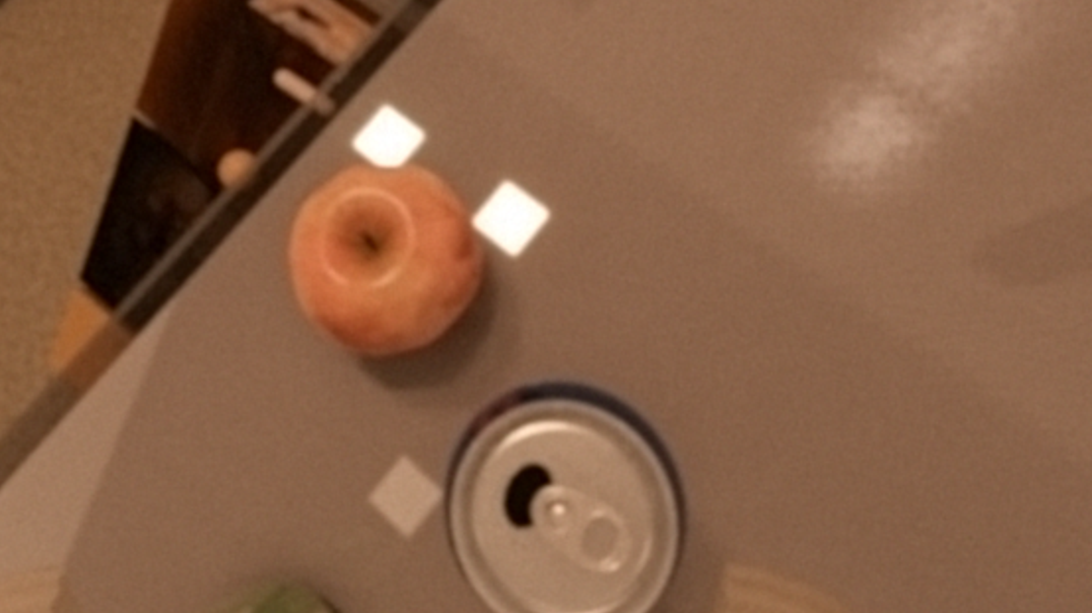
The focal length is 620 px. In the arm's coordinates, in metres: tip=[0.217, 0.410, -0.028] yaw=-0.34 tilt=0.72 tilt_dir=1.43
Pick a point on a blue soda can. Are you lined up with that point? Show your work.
Blue soda can: at (606, 521)
Spot straight below the gripper: (447, 505)
Offset right in the picture ≈ 0.042 m
Offset up in the picture ≈ -0.001 m
Picture right, in the arm's axes = (cos(yaw), sin(yaw)) = (cos(-0.34), sin(-0.34)) = (0.943, -0.333)
Picture up, in the arm's axes = (-sin(yaw), cos(yaw)) = (0.333, 0.943)
Move = offset right * picture right + offset up * picture up = 0.042 * (0.943, -0.333) + (-0.001) * (0.333, 0.943) = (0.039, -0.015) m
New position = tip + move = (0.217, 0.410) + (0.039, -0.015) = (0.256, 0.395) m
Distance to move = sqrt(0.039^2 + (-0.015)^2) = 0.042 m
Lined up (within 0.02 m)? 0.042 >= 0.02, so no
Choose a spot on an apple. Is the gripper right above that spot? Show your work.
Apple: at (412, 235)
Spot straight below the gripper: (447, 505)
Offset right in the picture ≈ -0.021 m
Offset up in the picture ≈ 0.087 m
Picture right, in the arm's axes = (cos(yaw), sin(yaw)) = (cos(-0.34), sin(-0.34)) = (0.943, -0.333)
Picture up, in the arm's axes = (-sin(yaw), cos(yaw)) = (0.333, 0.943)
Move = offset right * picture right + offset up * picture up = -0.021 * (0.943, -0.333) + 0.087 * (0.333, 0.943) = (0.009, 0.089) m
New position = tip + move = (0.217, 0.410) + (0.009, 0.089) = (0.226, 0.499) m
Distance to move = sqrt(0.009^2 + 0.089^2) = 0.089 m
Lined up (within 0.02 m)? 0.089 >= 0.02, so no
